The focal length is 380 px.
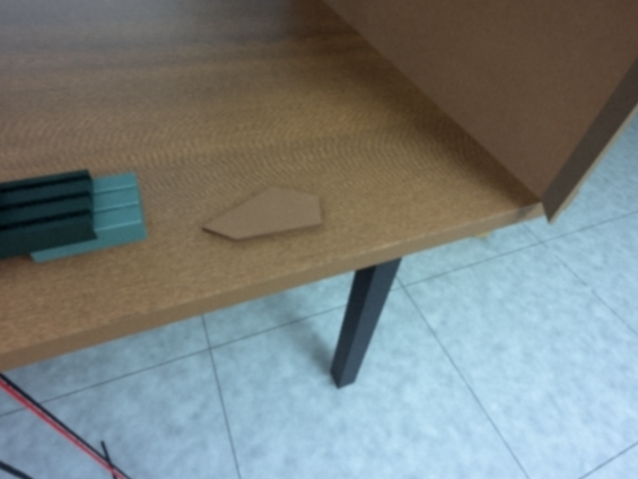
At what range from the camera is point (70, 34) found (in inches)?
21.34

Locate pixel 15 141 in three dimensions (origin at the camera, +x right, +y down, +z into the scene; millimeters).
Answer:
(-294, -95, 370)

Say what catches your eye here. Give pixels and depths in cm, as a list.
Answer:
- cardboard scrap (265,212): 32.7 cm

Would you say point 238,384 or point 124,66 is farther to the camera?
point 238,384

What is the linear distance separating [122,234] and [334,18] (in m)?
0.59

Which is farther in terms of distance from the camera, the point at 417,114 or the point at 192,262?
the point at 417,114

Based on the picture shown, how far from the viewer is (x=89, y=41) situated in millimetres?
533

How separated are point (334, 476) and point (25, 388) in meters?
0.75

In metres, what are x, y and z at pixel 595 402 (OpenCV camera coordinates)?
(0.727, 0.427, 1.010)

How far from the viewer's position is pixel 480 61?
16.29 inches

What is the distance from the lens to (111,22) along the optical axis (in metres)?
0.58

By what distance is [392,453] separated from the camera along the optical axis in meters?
0.89

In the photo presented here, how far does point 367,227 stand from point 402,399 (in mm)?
780

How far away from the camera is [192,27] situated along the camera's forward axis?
598 millimetres

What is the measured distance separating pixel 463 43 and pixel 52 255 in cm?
45.7

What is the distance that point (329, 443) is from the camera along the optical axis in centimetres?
89.4

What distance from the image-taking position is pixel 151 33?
57.0 cm
